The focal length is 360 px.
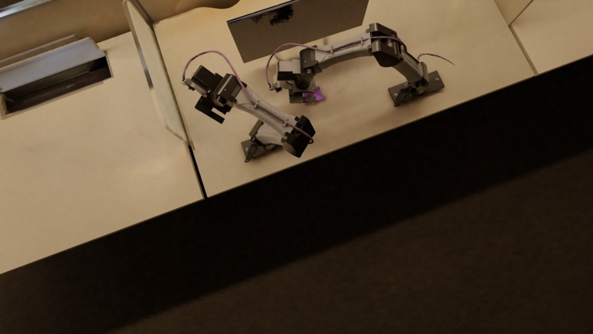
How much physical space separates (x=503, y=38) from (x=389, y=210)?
3.390 ft

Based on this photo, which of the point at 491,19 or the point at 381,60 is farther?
the point at 491,19

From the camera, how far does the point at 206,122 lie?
4.767 ft

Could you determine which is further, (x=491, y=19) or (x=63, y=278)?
(x=63, y=278)

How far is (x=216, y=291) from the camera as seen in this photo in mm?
2031

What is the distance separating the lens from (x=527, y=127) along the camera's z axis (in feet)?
7.015

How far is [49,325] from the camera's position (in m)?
2.034

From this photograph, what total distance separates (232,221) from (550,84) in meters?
2.080

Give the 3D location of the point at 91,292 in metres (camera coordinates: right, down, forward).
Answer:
(-1.175, 0.717, 2.060)

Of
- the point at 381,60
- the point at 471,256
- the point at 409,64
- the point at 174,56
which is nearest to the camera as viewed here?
the point at 381,60

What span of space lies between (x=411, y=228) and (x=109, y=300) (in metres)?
1.764

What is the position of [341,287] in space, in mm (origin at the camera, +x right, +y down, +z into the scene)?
(249, 670, 2006)

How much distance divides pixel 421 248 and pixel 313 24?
4.513 feet

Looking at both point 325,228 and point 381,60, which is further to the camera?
point 325,228

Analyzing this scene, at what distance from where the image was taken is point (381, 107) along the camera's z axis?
4.703ft

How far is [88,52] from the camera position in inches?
58.93

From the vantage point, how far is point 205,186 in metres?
1.402

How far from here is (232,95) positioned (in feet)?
3.230

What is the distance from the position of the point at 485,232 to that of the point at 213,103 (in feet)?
5.552

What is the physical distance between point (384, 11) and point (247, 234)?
1360 millimetres

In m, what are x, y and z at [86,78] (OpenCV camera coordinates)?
(-0.928, -0.391, 1.594)

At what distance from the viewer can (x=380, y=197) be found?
2.094 meters

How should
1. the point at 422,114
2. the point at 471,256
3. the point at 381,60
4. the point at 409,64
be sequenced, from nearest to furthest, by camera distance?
the point at 381,60 < the point at 409,64 < the point at 422,114 < the point at 471,256
